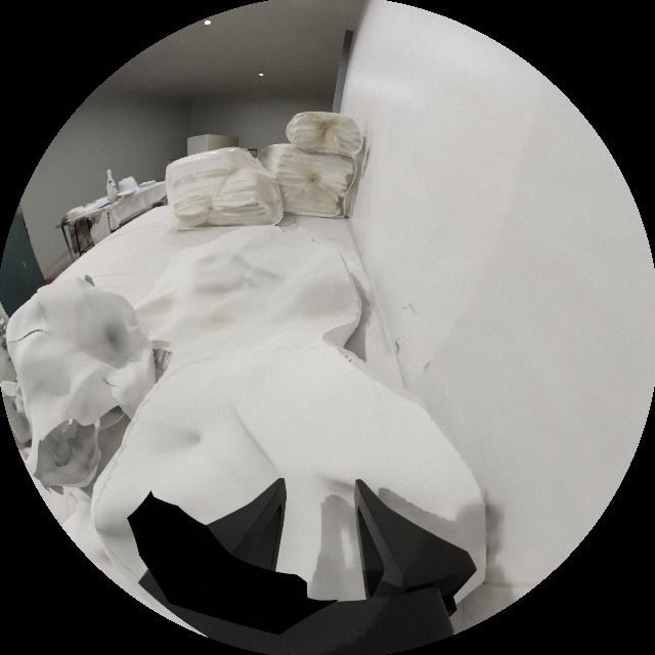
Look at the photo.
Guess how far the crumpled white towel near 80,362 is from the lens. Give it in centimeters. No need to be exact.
Seen from the camera, the crumpled white towel near 80,362 lies at a depth of 12 cm.
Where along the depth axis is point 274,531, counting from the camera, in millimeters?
The estimated depth of point 274,531 from the camera is 73 mm.
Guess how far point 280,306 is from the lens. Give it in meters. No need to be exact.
The distance between the lens and point 280,306 is 0.41 m.
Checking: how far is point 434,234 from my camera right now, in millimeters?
The camera is separated from point 434,234 by 310 mm.
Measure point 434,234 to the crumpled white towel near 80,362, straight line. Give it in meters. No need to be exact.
The 3D distance between point 434,234 and the crumpled white towel near 80,362 comes to 0.47 m.
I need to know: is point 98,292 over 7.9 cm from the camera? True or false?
True.
